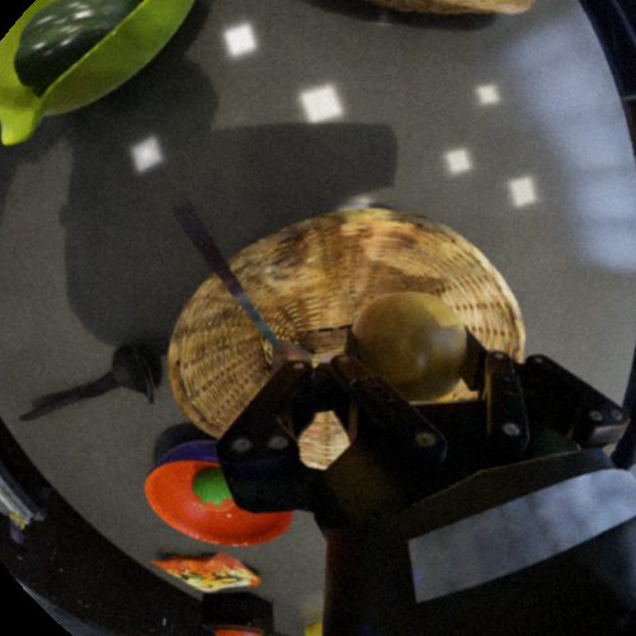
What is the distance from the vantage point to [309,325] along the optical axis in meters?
0.221

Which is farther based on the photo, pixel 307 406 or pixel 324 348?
pixel 324 348

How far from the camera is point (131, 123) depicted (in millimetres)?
162

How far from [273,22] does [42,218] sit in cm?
25.1

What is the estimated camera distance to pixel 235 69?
15.9 centimetres

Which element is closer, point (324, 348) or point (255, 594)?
point (324, 348)

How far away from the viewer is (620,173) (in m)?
0.206

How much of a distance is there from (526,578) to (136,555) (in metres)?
0.582

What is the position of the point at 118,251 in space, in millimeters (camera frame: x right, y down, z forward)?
(-156, -48, 193)

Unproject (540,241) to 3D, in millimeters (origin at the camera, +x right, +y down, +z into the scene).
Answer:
(214, -72, 225)

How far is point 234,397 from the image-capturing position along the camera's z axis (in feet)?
0.635

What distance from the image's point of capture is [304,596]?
398 mm

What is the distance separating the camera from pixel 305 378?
0.111 meters

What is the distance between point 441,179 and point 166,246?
0.215 m

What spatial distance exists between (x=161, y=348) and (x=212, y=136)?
16.6cm

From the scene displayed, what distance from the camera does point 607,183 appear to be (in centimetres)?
21.0

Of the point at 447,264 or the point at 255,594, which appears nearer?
the point at 447,264
